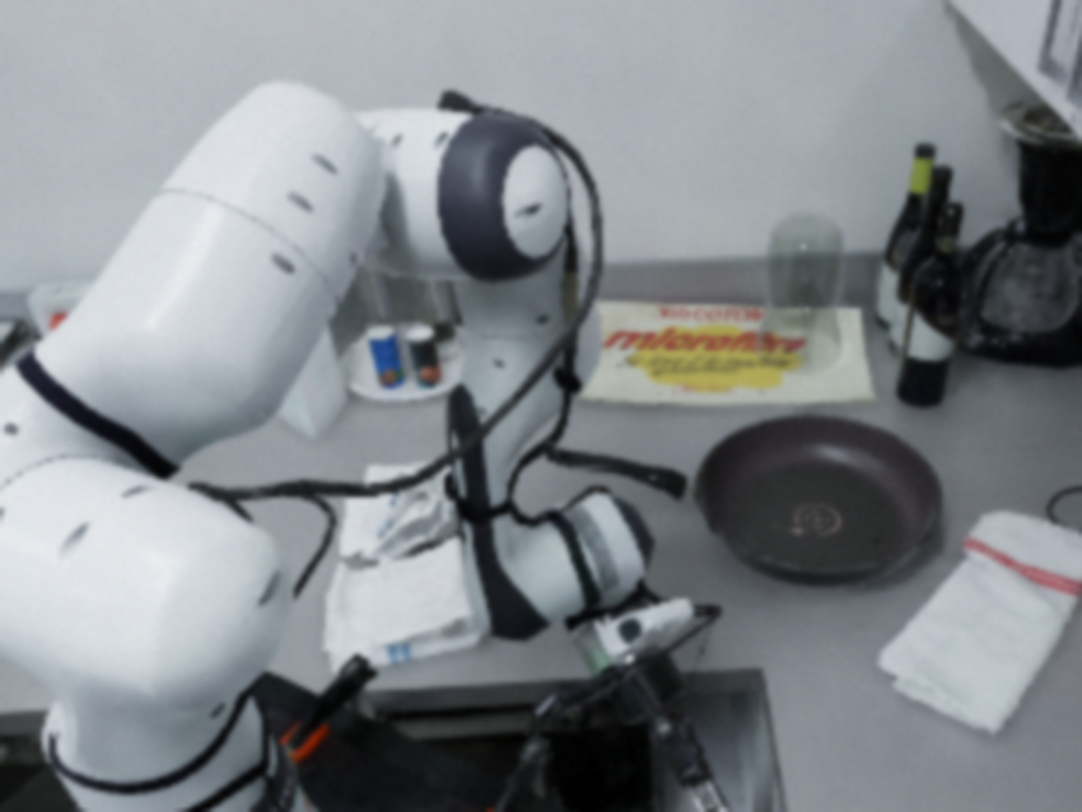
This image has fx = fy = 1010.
The white towel near (964, 656) measures 0.14 m across.
The vector from the transparent glass container near (810, 344) to the dark frying pan near (866, 488) has a length of 0.27 m.
Measured from the camera, the closer of the dark frying pan near (866, 488) and the white towel near (964, 656) is the white towel.
